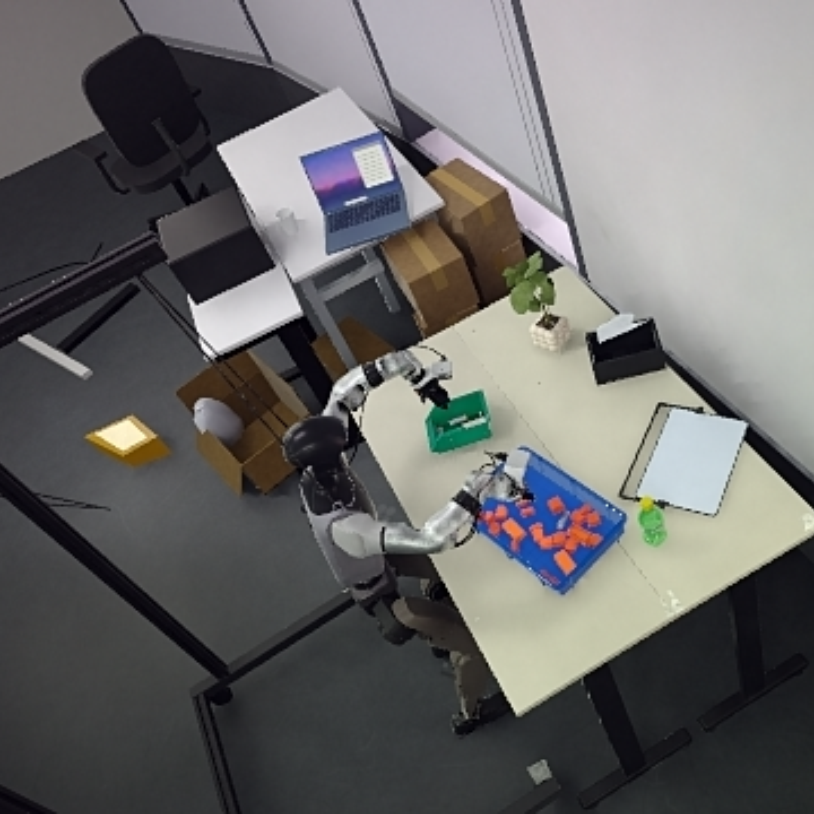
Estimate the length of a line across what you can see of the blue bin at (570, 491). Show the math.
Real span ≈ 25.4 cm
Edges: (521, 565), (577, 481)
Apparent span = sqrt((577 - 521)^2 + (565 - 481)^2) = 101 px
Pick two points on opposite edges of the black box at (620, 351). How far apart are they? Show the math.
Real span ≈ 20.8 cm
Edges: (590, 359), (660, 342)
Apparent span = sqrt((660 - 590)^2 + (359 - 342)^2) = 72 px
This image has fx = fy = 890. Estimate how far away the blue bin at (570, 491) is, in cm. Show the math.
Depth = focal length * real span / apparent span = 890 * 25.4 / 101 = 223.8 cm
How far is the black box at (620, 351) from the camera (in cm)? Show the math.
Depth = focal length * real span / apparent span = 890 * 20.8 / 72 = 257.1 cm
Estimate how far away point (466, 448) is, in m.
2.41
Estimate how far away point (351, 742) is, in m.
2.77
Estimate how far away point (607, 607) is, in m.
2.00
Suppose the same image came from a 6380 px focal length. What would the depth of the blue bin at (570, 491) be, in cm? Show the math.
Depth = focal length * real span / apparent span = 6380 * 25.4 / 101 = 1604.5 cm
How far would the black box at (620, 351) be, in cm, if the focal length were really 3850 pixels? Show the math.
Depth = focal length * real span / apparent span = 3850 * 20.8 / 72 = 1112.2 cm
